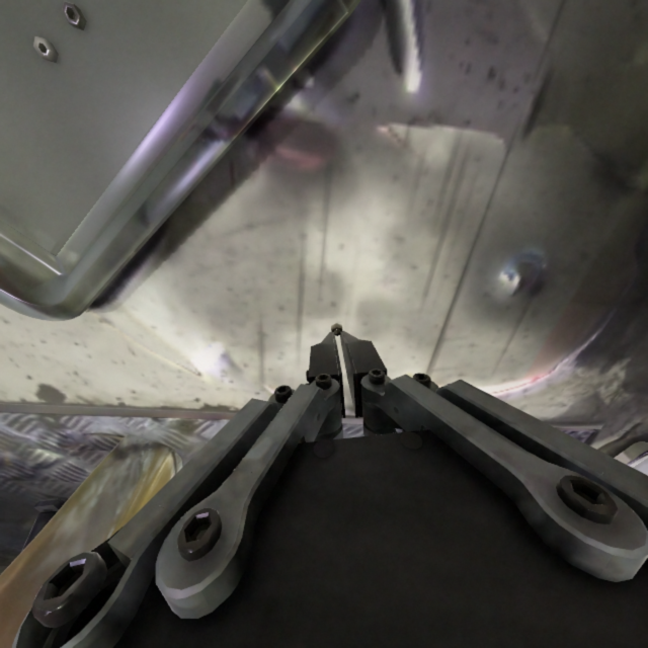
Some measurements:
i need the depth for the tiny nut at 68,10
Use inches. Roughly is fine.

From the viewpoint of this photo, the tiny nut at 68,10 is 4 in away.

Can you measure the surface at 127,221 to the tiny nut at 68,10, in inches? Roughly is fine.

distance from the surface at 127,221 to the tiny nut at 68,10 is roughly 4 in

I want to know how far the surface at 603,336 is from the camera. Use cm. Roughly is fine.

The estimated depth of the surface at 603,336 from the camera is 22 cm.

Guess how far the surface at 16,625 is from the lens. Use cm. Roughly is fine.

The range from the camera to the surface at 16,625 is 14 cm.

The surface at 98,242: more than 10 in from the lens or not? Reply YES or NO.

NO

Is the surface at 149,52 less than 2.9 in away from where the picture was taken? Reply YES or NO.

NO

